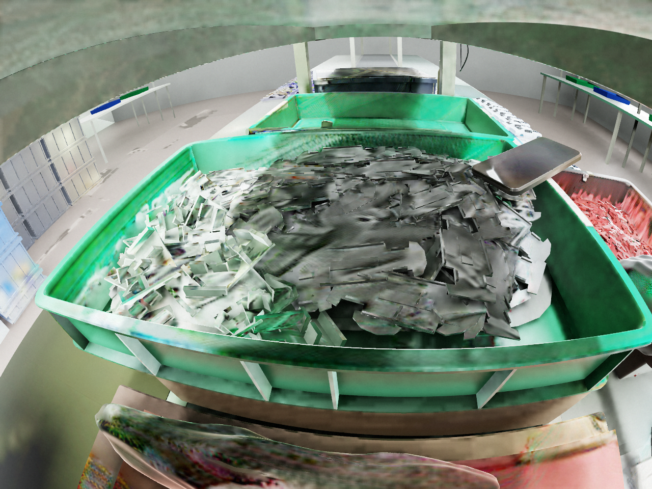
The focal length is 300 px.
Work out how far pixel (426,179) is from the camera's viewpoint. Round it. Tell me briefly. 33 cm or so.
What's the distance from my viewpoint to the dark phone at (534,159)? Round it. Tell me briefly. The depth is 30 cm.
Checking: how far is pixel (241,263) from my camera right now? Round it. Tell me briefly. It's roughly 26 cm from the lens.
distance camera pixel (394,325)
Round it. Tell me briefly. Approximately 21 cm.
